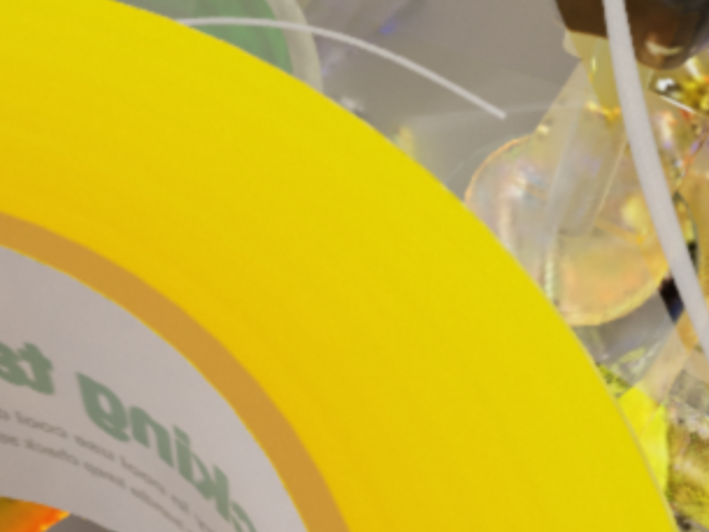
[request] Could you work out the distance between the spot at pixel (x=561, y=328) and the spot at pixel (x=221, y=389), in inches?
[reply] 0.9 inches
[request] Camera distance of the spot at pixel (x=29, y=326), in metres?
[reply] 0.115 metres
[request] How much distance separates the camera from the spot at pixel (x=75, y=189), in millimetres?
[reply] 107 millimetres
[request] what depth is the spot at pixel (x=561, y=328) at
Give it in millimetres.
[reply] 104 millimetres
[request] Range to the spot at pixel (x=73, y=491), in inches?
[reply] 5.8 inches
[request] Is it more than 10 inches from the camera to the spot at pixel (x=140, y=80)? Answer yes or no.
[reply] no
